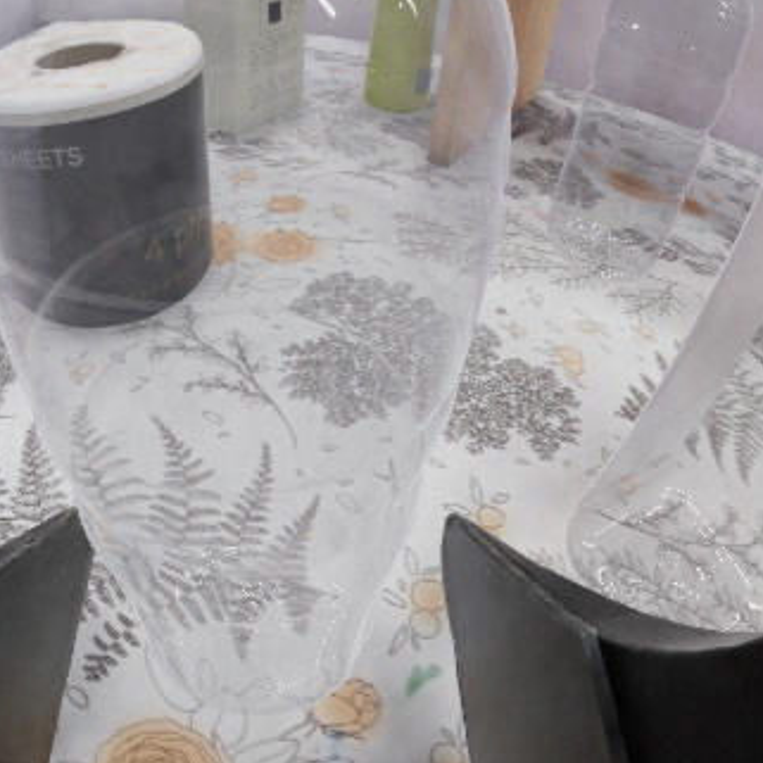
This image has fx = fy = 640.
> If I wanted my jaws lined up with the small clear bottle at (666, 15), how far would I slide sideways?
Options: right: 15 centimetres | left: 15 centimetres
right: 15 centimetres
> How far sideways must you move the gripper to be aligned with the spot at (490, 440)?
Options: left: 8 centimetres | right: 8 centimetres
right: 8 centimetres
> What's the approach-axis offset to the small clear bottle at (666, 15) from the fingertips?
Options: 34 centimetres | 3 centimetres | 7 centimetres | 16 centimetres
16 centimetres
